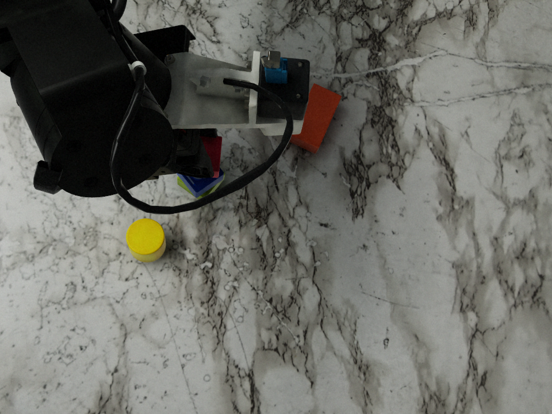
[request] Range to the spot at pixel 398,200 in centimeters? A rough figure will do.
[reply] 54 centimetres.
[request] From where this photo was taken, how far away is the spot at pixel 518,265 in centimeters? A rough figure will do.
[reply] 54 centimetres.
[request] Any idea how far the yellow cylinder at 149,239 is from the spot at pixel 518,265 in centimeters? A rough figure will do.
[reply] 34 centimetres.
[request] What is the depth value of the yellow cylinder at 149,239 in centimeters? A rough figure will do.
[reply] 46 centimetres.
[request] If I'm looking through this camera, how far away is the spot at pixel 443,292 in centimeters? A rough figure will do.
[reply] 52 centimetres.
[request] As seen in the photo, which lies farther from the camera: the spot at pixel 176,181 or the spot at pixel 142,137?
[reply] The spot at pixel 176,181.
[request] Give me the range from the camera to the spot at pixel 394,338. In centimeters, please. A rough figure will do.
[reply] 50 centimetres.
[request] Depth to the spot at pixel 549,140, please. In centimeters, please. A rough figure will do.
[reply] 59 centimetres.
